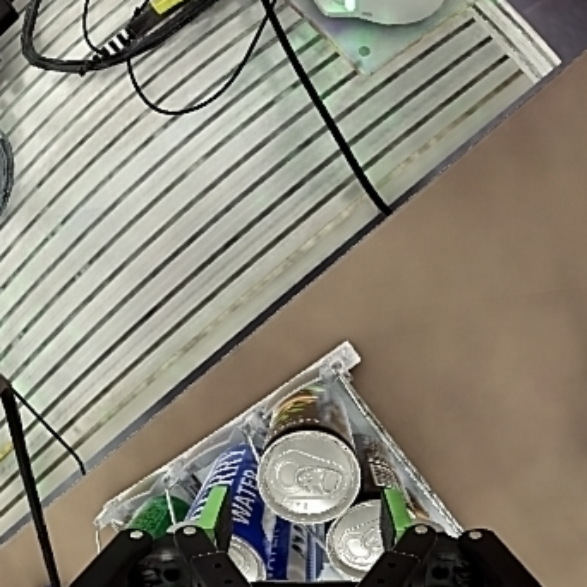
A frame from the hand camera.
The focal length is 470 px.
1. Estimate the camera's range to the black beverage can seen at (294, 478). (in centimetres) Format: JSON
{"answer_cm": 22.2}
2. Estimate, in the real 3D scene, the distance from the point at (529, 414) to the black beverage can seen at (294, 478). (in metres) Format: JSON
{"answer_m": 0.226}
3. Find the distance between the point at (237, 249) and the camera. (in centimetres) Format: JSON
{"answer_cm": 48.4}
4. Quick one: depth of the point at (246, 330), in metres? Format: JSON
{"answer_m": 1.252}
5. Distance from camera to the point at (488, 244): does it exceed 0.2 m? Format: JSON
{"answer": true}
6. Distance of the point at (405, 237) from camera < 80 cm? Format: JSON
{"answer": true}
